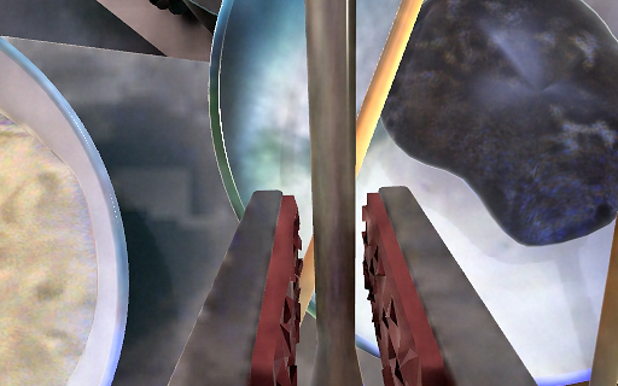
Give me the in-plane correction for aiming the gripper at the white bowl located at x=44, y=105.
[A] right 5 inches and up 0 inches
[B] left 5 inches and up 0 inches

B

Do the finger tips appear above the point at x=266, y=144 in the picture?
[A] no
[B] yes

A

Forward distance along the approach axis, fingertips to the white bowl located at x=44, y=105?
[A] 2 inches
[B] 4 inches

B

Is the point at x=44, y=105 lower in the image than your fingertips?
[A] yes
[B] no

B

